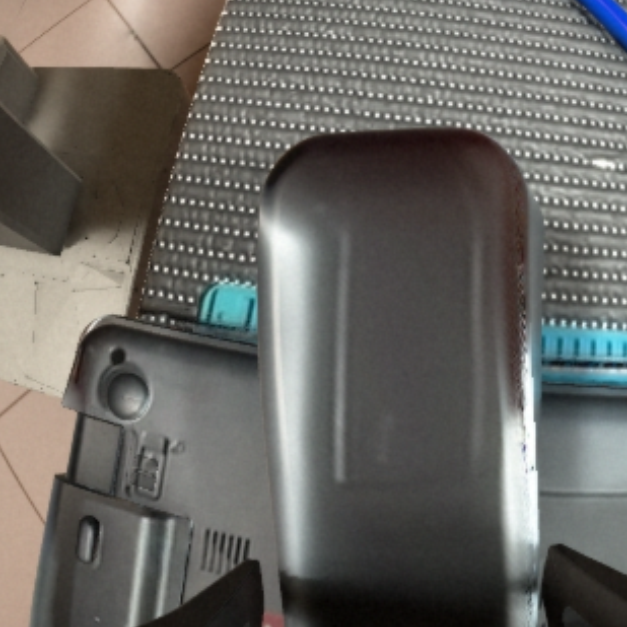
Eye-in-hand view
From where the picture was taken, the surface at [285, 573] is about eleven centimetres away.
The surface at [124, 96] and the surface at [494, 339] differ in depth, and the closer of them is the surface at [494, 339].
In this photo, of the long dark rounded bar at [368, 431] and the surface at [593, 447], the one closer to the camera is the long dark rounded bar at [368, 431].
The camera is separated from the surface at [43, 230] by sixty-eight centimetres.
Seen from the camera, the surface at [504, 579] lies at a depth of ten centimetres.
